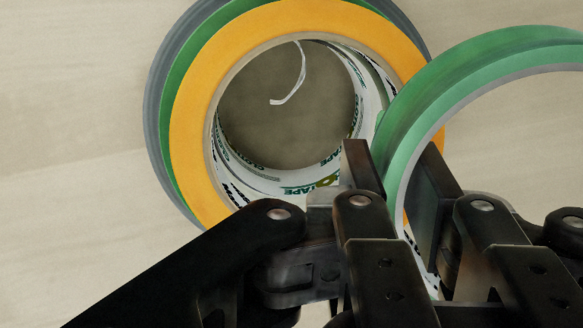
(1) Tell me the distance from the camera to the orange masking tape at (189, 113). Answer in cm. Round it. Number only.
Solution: 21
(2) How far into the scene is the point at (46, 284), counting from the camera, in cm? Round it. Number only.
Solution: 33
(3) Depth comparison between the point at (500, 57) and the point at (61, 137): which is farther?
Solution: point at (61, 137)
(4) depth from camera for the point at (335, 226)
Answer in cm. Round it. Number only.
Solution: 12
